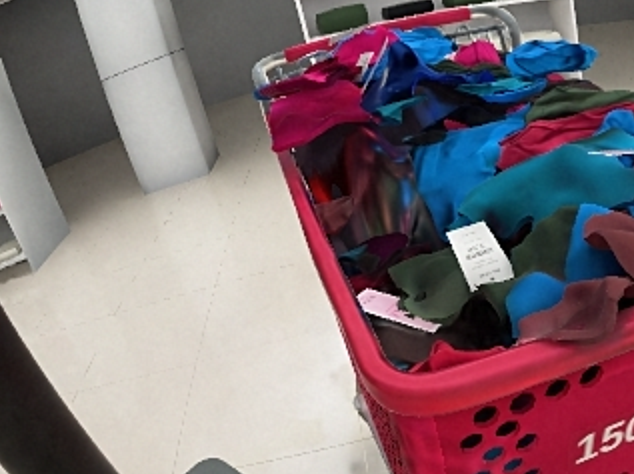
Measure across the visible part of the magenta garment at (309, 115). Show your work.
Physical size ~ 12.9 cm
Edges: (270, 128), (361, 98)
Size in the image = sqrt((361 - 270)**2 + (128 - 98)**2) = 96 px
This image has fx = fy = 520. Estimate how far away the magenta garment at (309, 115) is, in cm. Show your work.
Depth = focal length * physical size / size in the image = 520 * 12.9 / 96 = 69.9 cm
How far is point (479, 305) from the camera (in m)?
0.471
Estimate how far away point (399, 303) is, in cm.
52.6
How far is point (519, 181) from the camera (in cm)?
54.6
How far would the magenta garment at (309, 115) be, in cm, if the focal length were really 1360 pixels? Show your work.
Depth = focal length * physical size / size in the image = 1360 * 12.9 / 96 = 182.8 cm
